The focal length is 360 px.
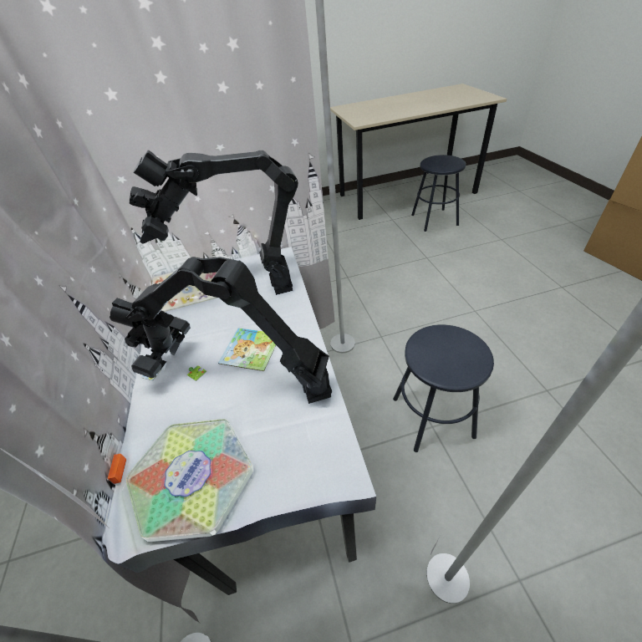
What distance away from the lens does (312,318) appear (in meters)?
1.134

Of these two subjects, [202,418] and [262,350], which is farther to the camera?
[262,350]

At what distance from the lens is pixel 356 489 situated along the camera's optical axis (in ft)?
2.457

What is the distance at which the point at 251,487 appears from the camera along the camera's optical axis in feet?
2.532

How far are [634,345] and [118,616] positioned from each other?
1.669 meters

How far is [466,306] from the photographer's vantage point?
7.105 ft

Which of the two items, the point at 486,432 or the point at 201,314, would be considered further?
the point at 486,432

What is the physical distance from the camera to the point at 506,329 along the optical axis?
78.88 inches

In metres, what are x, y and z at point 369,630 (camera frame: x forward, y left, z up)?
(1.146, -0.155, -0.998)

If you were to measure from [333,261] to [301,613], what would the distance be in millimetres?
2027

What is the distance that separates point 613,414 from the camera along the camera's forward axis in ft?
5.226

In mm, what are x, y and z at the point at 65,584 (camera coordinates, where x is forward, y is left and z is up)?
(1311, 941, -972)

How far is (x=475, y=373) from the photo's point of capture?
1.265 m

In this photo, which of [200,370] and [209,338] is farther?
[209,338]

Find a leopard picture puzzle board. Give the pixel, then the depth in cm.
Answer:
(225,358), 104.3 cm

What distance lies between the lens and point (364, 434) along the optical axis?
5.348 ft

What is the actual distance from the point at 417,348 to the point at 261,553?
0.969 m

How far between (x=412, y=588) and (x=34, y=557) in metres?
1.436
